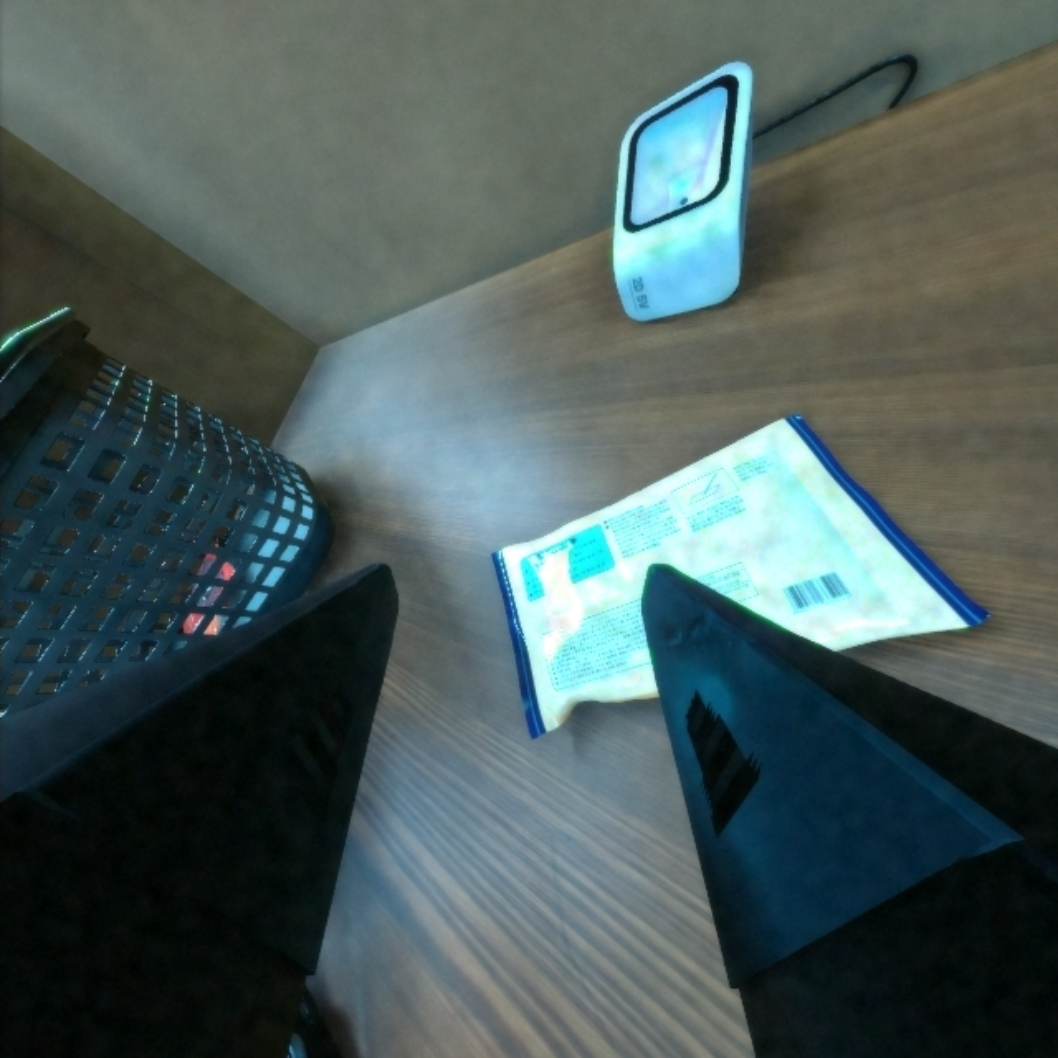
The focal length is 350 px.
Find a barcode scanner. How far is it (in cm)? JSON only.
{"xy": [693, 181], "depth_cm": 27.6}
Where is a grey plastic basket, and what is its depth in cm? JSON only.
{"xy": [37, 387], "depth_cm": 25.3}
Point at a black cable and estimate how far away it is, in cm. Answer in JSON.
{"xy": [901, 58], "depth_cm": 23.5}
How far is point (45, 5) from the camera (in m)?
0.339
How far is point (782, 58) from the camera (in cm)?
25.6
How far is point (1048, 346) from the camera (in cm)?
17.5
